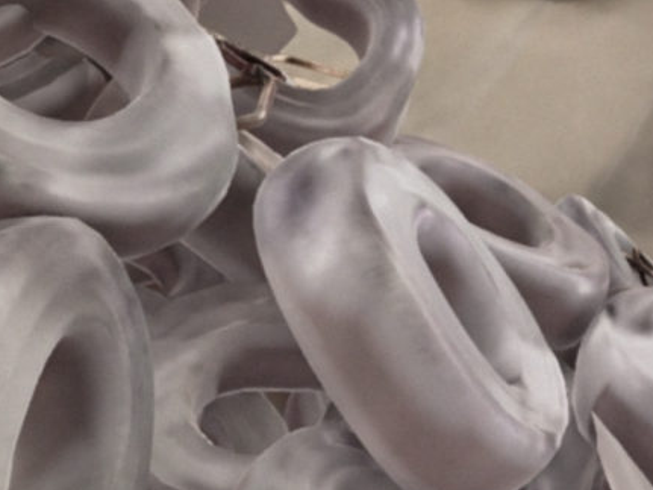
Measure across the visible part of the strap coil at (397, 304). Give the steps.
Real span ≈ 9.4 cm
Edges: (294, 150), (520, 488)
Span in the image = √((520 - 294)² + (488 - 150)²) = 407 px
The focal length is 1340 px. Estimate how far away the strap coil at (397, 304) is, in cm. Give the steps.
Distance from the camera = focal length · real span / span in the image = 1340 · 9.4 / 407 = 30.9 cm
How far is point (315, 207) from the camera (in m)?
0.294
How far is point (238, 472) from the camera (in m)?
0.319
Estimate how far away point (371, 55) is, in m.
0.397
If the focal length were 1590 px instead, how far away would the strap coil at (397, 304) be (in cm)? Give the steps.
Distance from the camera = focal length · real span / span in the image = 1590 · 9.4 / 407 = 36.7 cm
